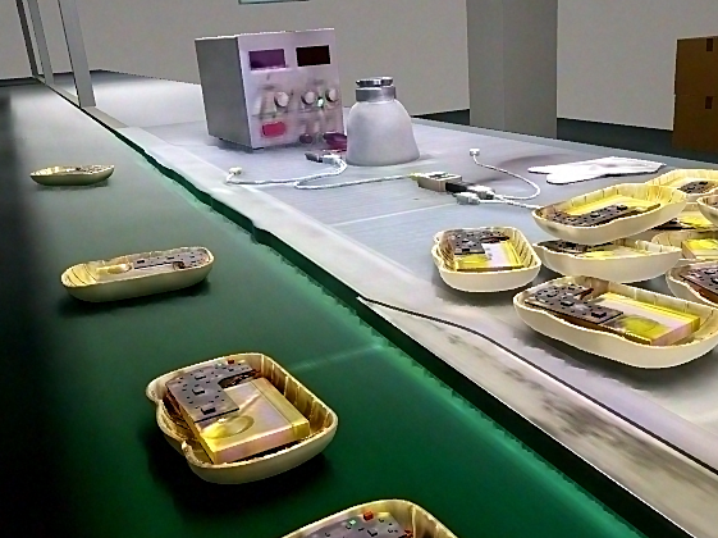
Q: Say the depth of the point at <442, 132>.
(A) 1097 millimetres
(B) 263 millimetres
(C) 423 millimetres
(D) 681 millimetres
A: A
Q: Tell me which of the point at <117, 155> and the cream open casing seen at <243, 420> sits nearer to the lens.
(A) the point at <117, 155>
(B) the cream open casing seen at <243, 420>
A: B
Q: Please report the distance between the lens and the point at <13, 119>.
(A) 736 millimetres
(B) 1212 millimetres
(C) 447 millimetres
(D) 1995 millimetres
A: D
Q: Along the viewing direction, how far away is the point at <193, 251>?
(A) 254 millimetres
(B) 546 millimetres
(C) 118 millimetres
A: B
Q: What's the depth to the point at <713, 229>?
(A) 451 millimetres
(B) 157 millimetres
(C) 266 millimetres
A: A
